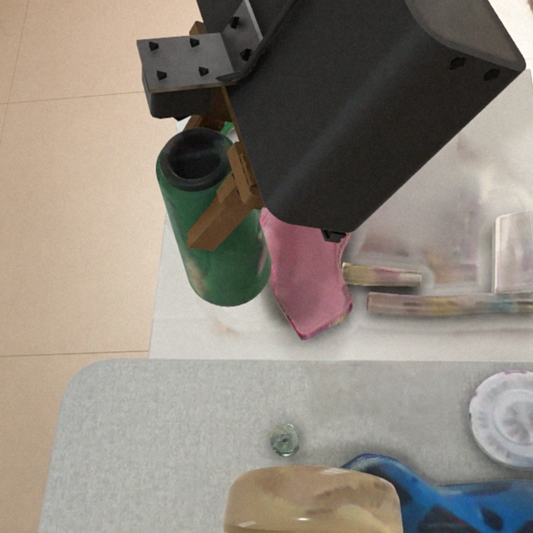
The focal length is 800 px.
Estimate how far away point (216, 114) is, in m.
0.368
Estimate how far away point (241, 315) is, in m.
0.666
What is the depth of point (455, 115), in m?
0.257
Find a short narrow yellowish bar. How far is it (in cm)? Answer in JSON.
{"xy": [352, 271], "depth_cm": 65.3}
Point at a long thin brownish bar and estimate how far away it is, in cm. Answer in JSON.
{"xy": [429, 305], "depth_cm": 63.0}
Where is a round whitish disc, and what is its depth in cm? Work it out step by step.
Pixel: (526, 435)
Edges: (521, 370), (521, 470)
Span in the image = 470 − 370 = 100 px
True span ≈ 6.9 cm
Distance = focal length × true span / span in the image = 800 × 6.9 / 100 = 55.2 cm
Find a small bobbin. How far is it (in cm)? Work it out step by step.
Pixel: (277, 444)
Edges: (285, 424), (285, 456)
Span in the image = 456 − 424 = 32 px
True span ≈ 2.2 cm
Distance = focal length × true span / span in the image = 800 × 2.2 / 32 = 55.0 cm
